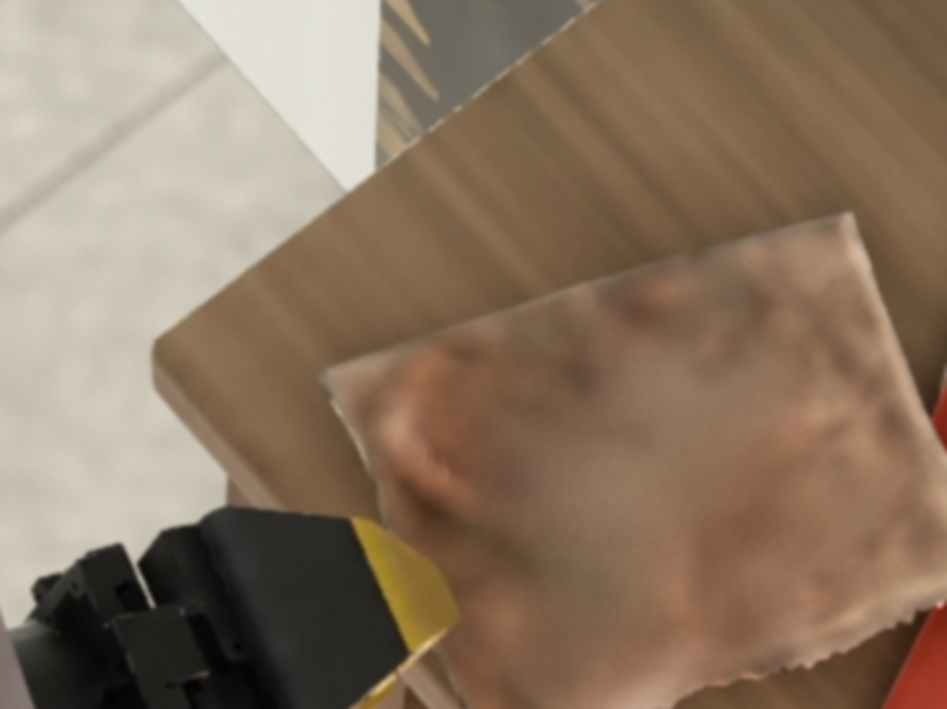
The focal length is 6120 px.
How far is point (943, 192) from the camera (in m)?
1.55
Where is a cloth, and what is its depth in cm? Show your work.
Pixel: (777, 511)
Edges: (600, 277), (738, 677)
Apparent size = sqrt((738 - 600)^2 + (677 - 277)^2) = 423 px
Real size ≈ 10.7 cm
Distance from the camera = focal length * real size / apparent size = 6120 * 10.7 / 423 = 154.8 cm
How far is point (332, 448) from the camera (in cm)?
153.6
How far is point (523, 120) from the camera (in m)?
1.56
